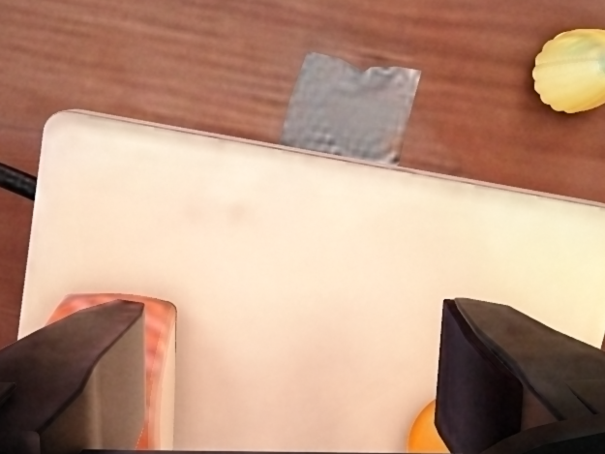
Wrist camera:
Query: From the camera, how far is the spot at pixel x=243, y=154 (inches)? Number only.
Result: 6
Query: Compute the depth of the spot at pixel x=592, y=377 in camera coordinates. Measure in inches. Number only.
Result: 3
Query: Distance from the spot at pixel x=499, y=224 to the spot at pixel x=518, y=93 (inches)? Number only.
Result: 4
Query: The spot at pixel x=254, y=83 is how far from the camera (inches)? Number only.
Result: 9
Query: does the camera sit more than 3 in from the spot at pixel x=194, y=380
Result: yes
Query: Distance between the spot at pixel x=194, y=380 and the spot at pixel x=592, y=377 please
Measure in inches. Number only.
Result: 4
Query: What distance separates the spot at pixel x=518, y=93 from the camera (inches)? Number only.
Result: 9
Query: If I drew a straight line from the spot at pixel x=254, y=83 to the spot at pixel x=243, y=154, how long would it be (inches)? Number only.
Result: 4
